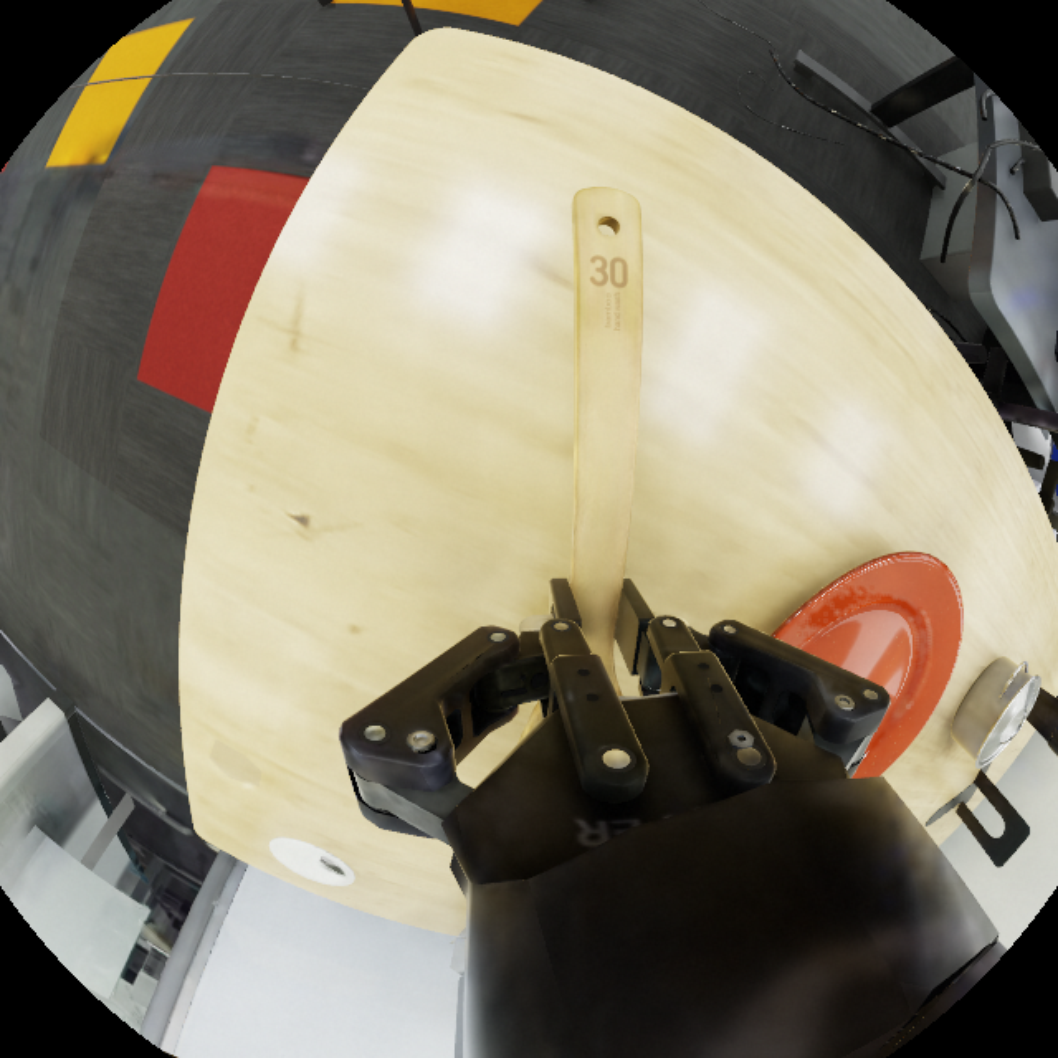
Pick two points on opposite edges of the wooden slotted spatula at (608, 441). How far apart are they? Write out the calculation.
Actual size ~ 2.2 cm
Opposite edges: (574, 441), (638, 441)
Size in pixels = 638 - 574 = 64 px
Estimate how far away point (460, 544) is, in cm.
21.6
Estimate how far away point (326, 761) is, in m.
0.263
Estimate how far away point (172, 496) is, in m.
0.918
